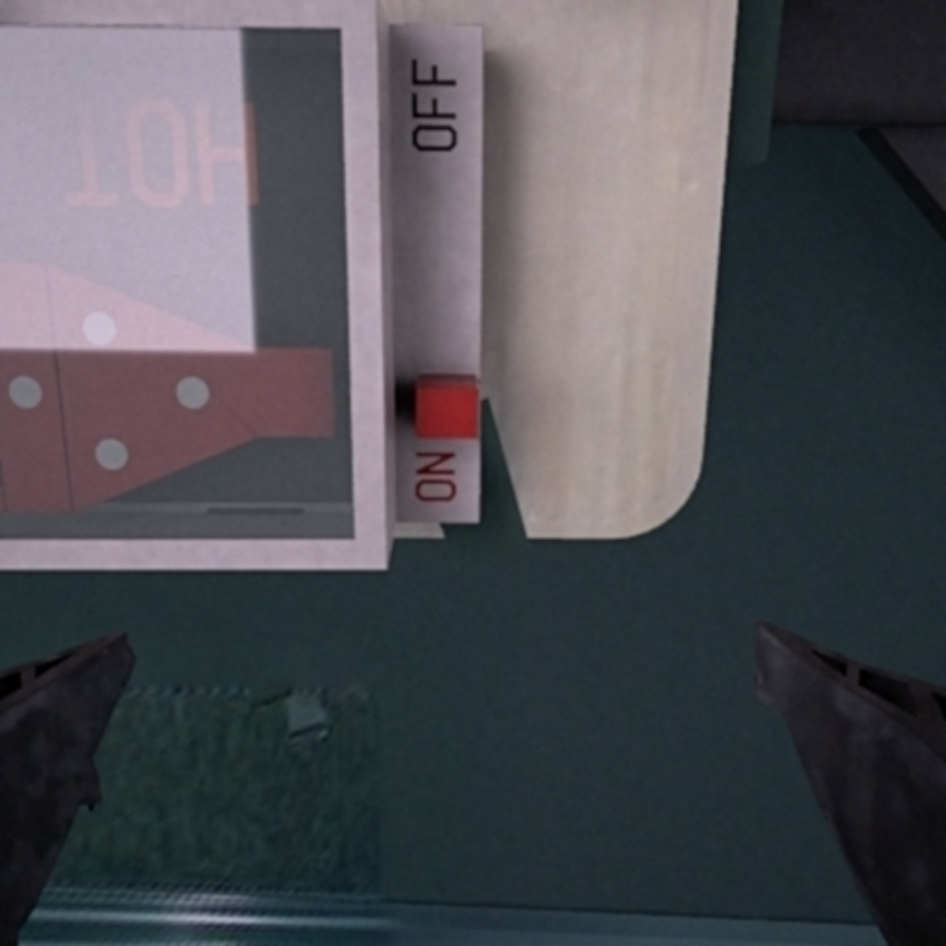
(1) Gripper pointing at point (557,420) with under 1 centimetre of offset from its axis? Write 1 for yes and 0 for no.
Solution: 0
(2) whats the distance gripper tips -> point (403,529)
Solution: 14.6 centimetres
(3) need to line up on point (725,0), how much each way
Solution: 6.8 centimetres right, then 10.7 centimetres up
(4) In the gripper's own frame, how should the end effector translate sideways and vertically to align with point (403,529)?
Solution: 1.3 centimetres left, then 3.0 centimetres down
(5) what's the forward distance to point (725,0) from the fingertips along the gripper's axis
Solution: 14.6 centimetres
